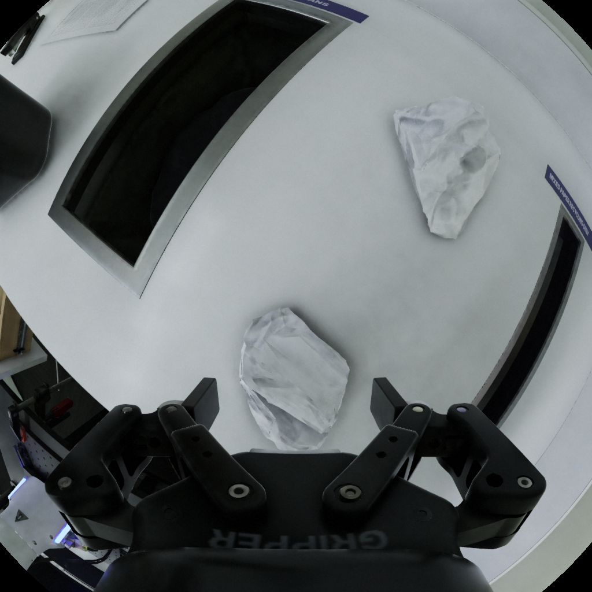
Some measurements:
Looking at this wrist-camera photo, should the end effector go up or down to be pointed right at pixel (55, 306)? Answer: In the wrist camera frame, the gripper points at pixel (55, 306) by going up.
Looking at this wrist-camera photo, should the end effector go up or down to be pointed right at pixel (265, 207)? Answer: In the wrist camera frame, the gripper points at pixel (265, 207) by going up.
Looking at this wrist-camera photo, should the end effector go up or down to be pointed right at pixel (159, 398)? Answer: In the wrist camera frame, the gripper points at pixel (159, 398) by going down.
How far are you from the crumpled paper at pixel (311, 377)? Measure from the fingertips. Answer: Measured from the fingertips, the crumpled paper at pixel (311, 377) is 1.6 centimetres away.
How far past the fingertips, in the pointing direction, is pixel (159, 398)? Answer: Counting only the direction the gripper points, pixel (159, 398) is ahead of the jaw tips by 5.0 centimetres.
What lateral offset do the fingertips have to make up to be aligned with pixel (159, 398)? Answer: The left/right gap between the gripper fingers and pixel (159, 398) measures 12.2 centimetres left.
